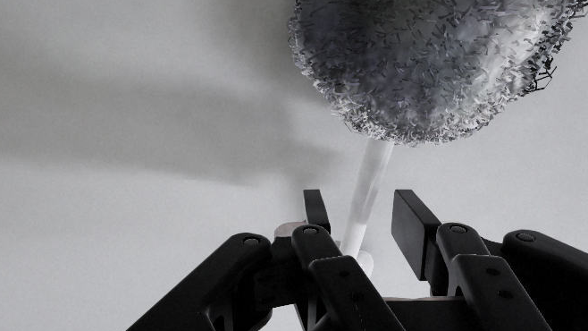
* **the surface at x=216, y=29 to the cleaning brush @ x=454, y=39 straight line (inches):** 3.3
* **Distance (the surface at x=131, y=241, the surface at x=280, y=109) (inches):** 4.6
* **viewer distance to the cleaning brush @ x=454, y=39 (inches):** 3.9
* **the surface at x=216, y=29 depth estimate (inches):** 5.7
* **the surface at x=131, y=241 vs the surface at x=280, y=109 farther:** surface at x=131, y=241
